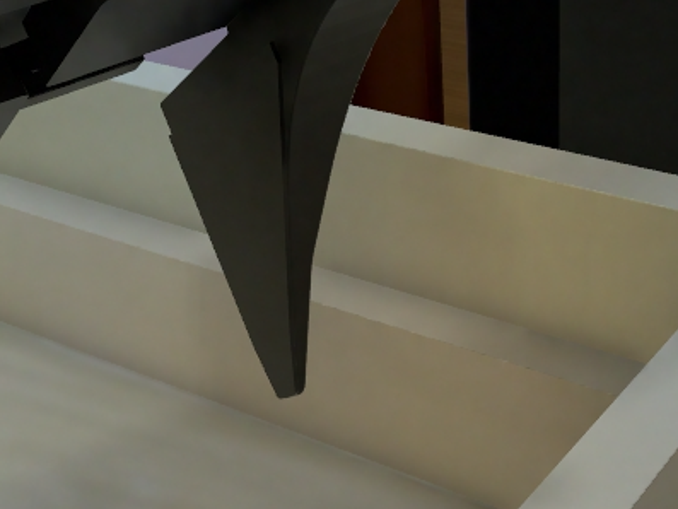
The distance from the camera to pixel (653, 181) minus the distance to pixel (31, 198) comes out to -13cm.
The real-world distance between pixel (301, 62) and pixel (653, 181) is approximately 12cm.
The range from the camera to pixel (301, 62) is 25cm.
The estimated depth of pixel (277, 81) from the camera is 26cm.
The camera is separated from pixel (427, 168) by 36cm.
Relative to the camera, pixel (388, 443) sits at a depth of 39cm.
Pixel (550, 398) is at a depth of 35cm.
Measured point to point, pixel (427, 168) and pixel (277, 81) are 11cm apart.
